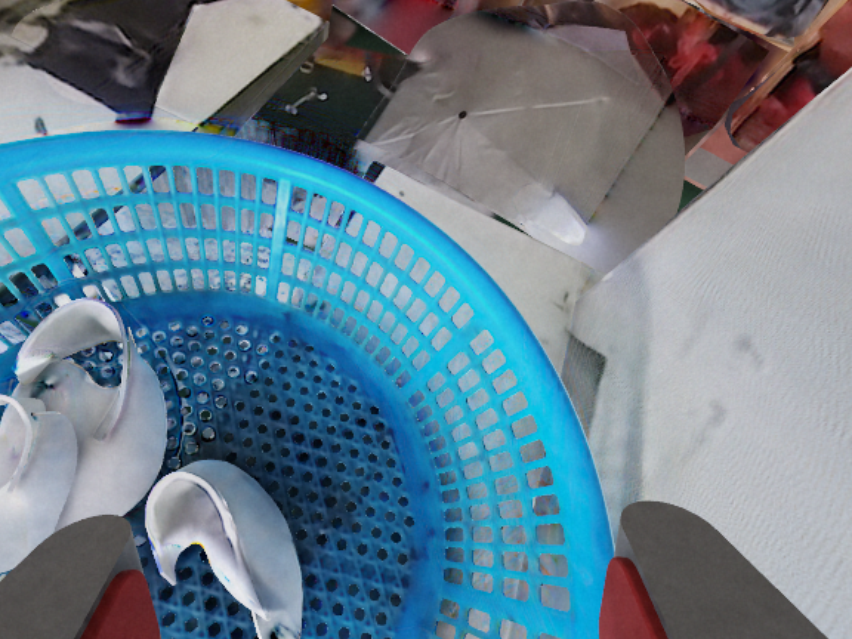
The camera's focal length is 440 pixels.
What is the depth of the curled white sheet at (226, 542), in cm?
30.4
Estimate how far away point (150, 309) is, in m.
0.401
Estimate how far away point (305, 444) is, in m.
0.371
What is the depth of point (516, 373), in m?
0.305
